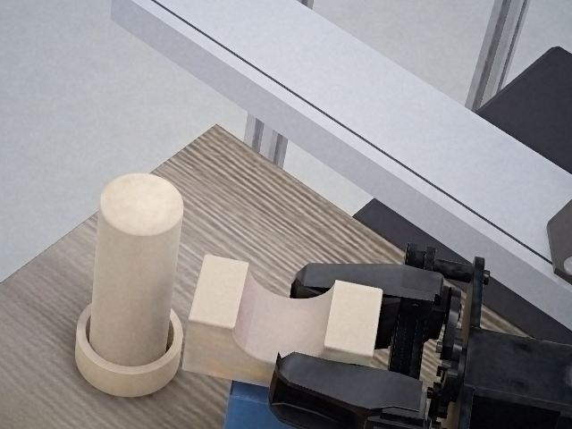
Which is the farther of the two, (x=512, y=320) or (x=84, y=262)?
(x=512, y=320)

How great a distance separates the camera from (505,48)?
125.8cm

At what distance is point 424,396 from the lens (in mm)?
544

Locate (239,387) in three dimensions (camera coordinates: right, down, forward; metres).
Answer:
(-0.016, 0.060, 0.577)

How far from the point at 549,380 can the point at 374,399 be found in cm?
6.2

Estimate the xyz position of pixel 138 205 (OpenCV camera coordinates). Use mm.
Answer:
(-51, -3, 583)

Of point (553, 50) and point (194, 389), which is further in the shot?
point (553, 50)

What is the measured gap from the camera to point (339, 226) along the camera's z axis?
0.71 m

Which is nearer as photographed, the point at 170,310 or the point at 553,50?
the point at 170,310

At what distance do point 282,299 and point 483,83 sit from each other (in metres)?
0.75

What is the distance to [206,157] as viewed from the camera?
730mm

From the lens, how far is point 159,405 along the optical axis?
0.64 metres

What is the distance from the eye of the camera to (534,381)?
1.828ft

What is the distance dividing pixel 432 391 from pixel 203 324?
0.274ft

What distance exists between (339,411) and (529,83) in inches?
25.56

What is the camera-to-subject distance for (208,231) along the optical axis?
0.70 meters

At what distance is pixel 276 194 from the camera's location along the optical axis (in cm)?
72.1
